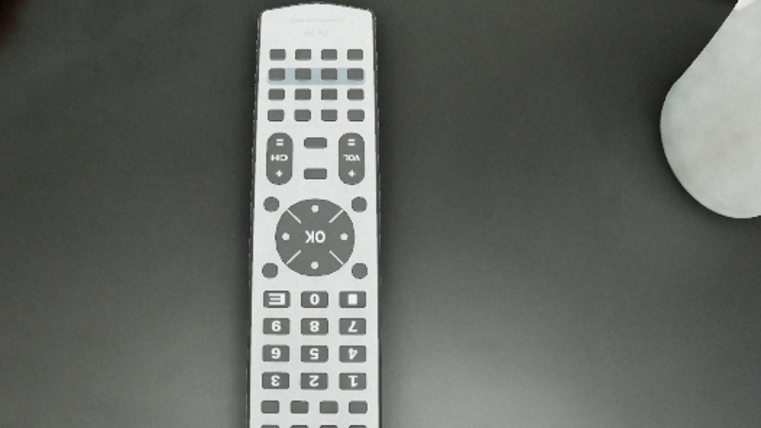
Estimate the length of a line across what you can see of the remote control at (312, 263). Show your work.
Physical size ~ 4.8 cm
Opposite edges: (249, 263), (380, 263)
Apparent size = 380 - 249 = 131 px
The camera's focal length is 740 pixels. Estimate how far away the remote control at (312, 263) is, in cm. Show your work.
Distance = focal length * physical size / apparent size = 740 * 4.8 / 131 = 27.1 cm
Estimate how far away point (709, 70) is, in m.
0.254
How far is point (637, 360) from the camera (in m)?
0.282
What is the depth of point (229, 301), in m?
0.288
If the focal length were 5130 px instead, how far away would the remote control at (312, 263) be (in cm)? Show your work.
Distance = focal length * physical size / apparent size = 5130 * 4.8 / 131 = 188.0 cm
